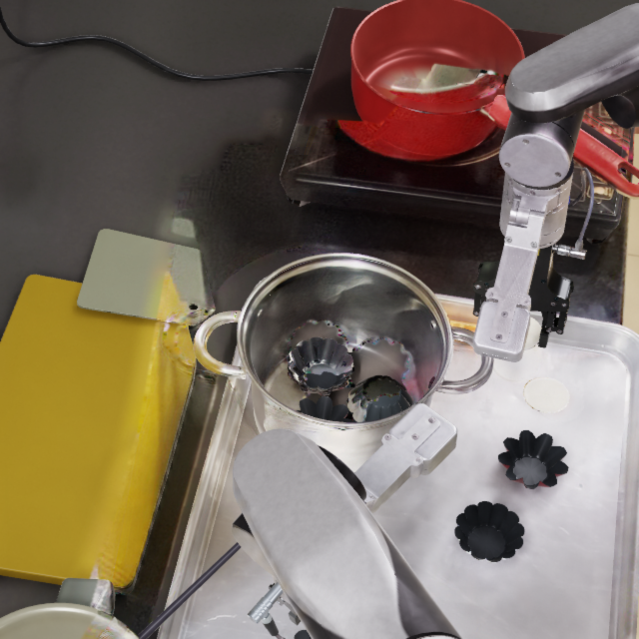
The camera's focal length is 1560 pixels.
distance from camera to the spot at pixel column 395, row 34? 5.7 feet
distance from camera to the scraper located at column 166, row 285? 5.3 feet
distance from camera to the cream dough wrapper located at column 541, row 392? 5.1 feet
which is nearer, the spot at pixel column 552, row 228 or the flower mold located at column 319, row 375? the spot at pixel column 552, row 228
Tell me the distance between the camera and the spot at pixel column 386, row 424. 4.6 feet
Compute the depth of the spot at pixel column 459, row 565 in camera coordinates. 4.7 feet
